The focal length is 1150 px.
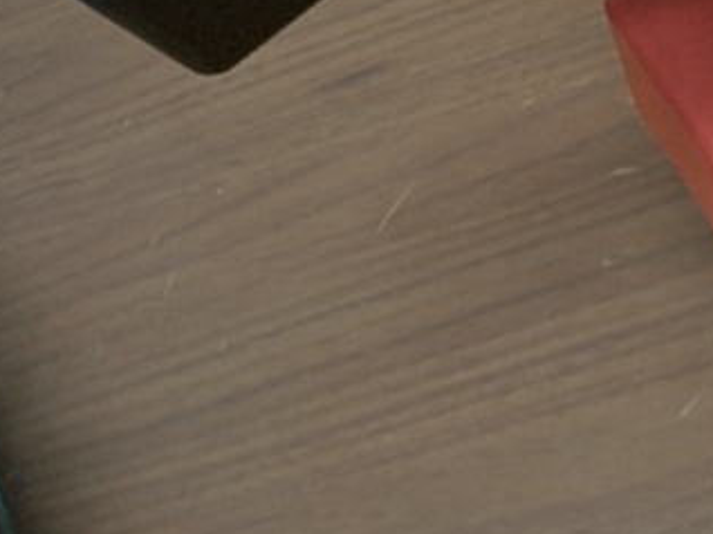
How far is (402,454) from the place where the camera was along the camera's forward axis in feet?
0.95

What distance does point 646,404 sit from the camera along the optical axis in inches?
10.63

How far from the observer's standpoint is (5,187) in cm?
37.3

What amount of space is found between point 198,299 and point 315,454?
0.197 feet

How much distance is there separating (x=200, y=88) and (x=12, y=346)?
0.307 ft

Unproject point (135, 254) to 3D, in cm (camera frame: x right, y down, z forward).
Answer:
(-6.4, -0.4, 34.4)

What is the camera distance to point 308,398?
1.001 feet

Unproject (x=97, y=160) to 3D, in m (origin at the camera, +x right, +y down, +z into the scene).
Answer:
(-0.079, -0.033, 0.363)

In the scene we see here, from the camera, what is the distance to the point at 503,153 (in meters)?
0.31

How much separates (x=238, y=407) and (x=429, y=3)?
0.424ft

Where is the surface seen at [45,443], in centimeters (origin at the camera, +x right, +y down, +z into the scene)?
(-8.4, 4.8, 33.1)

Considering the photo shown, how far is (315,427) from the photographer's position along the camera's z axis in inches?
11.87

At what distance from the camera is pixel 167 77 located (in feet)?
1.20

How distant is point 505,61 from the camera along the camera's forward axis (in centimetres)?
32.0

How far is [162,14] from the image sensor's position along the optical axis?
4.26 inches
